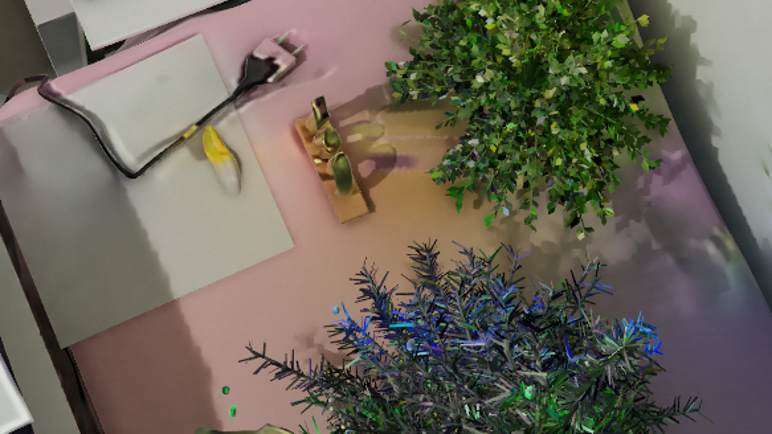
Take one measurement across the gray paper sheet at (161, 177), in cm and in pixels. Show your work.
Actual size: about 22.0 cm
Endpoints: (17, 240), (248, 140)
Apparent size = sqrt((248 - 17)^2 + (240 - 140)^2) = 252 px
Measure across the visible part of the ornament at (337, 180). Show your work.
Actual size: about 10.1 cm
Endpoints: (311, 114), (352, 219)
Apparent size = sqrt((352 - 311)^2 + (219 - 114)^2) = 113 px
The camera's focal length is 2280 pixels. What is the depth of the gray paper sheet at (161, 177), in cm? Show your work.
Distance = focal length * actual size / apparent size = 2280 * 22.0 / 252 = 199.0 cm
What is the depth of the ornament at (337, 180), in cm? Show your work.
Distance = focal length * actual size / apparent size = 2280 * 10.1 / 113 = 203.8 cm
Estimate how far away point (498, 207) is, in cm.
200.0
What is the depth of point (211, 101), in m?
2.049
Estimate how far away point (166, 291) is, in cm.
201.0
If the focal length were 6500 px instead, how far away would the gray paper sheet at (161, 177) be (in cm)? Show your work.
Distance = focal length * actual size / apparent size = 6500 * 22.0 / 252 = 567.5 cm
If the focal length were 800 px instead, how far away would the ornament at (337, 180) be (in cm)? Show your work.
Distance = focal length * actual size / apparent size = 800 * 10.1 / 113 = 71.5 cm
